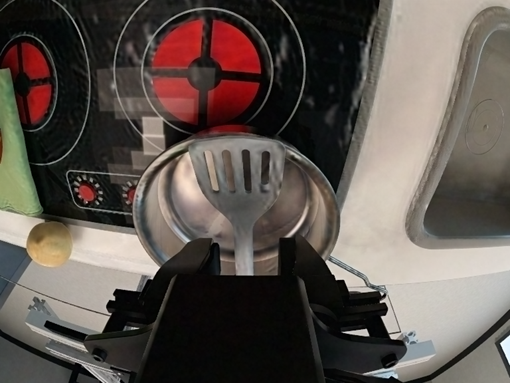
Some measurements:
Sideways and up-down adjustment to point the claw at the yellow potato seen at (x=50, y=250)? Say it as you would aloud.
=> one hundred thirty-six millimetres to the left, then seventeen millimetres down
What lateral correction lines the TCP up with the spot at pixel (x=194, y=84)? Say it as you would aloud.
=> twenty-four millimetres to the left
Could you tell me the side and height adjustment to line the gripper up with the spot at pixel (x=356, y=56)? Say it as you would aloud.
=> fifty millimetres to the right, then ninety millimetres up
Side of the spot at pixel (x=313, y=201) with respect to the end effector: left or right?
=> right
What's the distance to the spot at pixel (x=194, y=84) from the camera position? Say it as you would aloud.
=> one hundred eleven millimetres
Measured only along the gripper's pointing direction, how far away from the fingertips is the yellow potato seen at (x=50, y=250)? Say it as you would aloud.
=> nine millimetres
